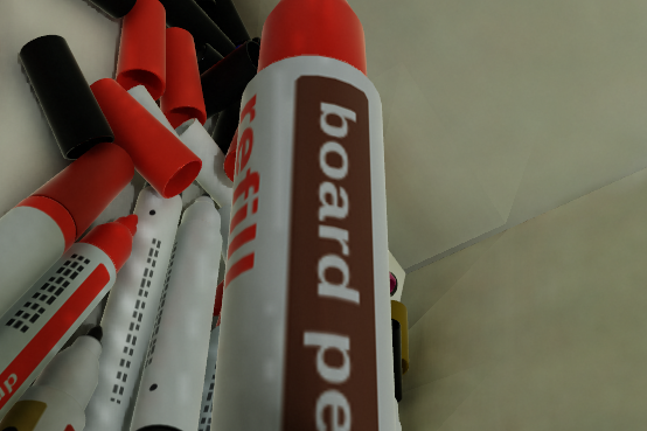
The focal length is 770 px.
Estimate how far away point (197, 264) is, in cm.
24.4
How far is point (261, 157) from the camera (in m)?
0.082
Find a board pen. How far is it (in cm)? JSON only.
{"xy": [318, 430], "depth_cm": 6.4}
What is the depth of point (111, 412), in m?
0.199
